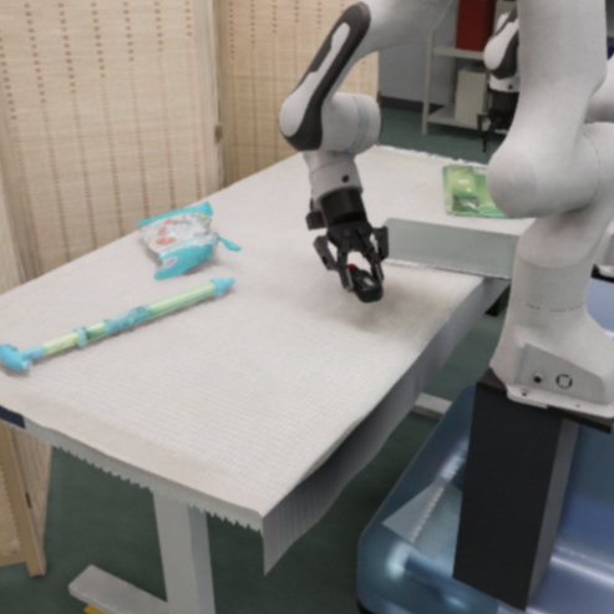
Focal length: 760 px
Operator: Length of the straight line joining the surface at (542, 54) and the surface at (361, 26) (cm)? Reply in plain English.
Robot: Just about 28.5 centimetres.
Operator: How far is the surface at (57, 96) from where the picture was taken (cm)? Reply in plain English.
Robot: Looks like 176.3 centimetres.
Operator: What is the depth value of the surface at (346, 468) (cm)? Reply in plain English.
Robot: The depth is 109.6 centimetres.
Operator: camera to the surface at (316, 123) distance pls
[cm] Reply in plain English.
Robot: Roughly 119.4 centimetres from the viewpoint.
Operator: In this image, which is closer: the surface at (361, 26) or the surface at (542, 54)? Reply in plain English.
Robot: Going with the surface at (542, 54).
Operator: How far is the surface at (278, 72) from me, looking through this camera (cm)? Reply in plain English.
Robot: About 227.7 centimetres.
Operator: distance camera the surface at (254, 21)
[cm] Reply in plain English.
Robot: Approximately 222.8 centimetres.
Operator: How long would a straight line from the surface at (316, 123) to the surface at (57, 96) be (cm)? Reply in plain English.
Robot: Roughly 83.7 centimetres.
